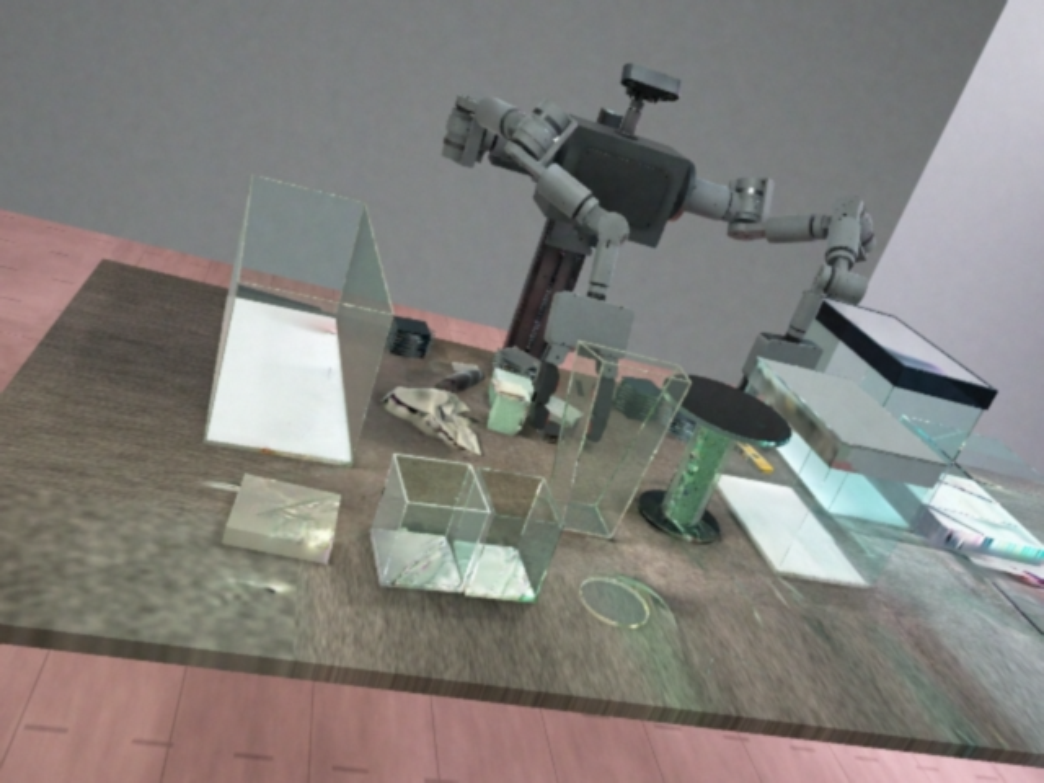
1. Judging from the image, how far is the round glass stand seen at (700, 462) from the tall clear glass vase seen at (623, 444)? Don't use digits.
twenty-two centimetres
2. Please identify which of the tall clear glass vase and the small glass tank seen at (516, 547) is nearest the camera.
the small glass tank
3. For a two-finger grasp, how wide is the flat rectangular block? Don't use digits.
sixteen centimetres
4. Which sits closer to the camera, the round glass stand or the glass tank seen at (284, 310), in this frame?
the glass tank
